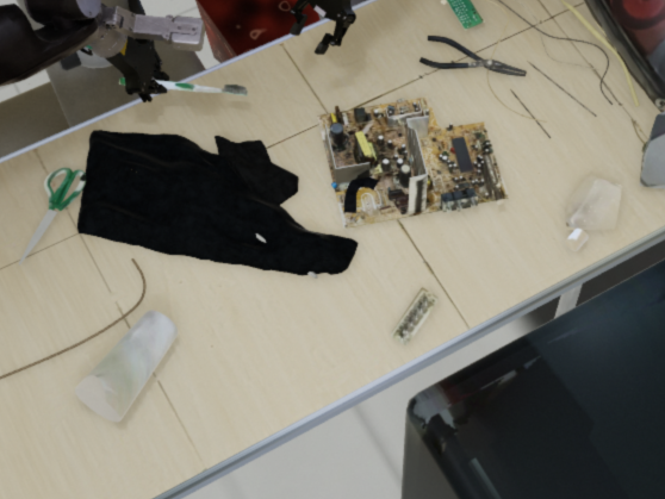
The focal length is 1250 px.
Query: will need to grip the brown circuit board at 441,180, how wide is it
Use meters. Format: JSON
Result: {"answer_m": 0.26}
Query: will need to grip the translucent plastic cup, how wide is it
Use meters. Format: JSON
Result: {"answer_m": 0.06}
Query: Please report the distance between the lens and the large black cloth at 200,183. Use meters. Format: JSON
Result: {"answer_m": 1.84}
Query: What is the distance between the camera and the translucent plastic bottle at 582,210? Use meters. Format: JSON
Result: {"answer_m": 1.88}
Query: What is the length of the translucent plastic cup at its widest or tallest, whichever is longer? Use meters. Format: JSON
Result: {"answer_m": 0.16}
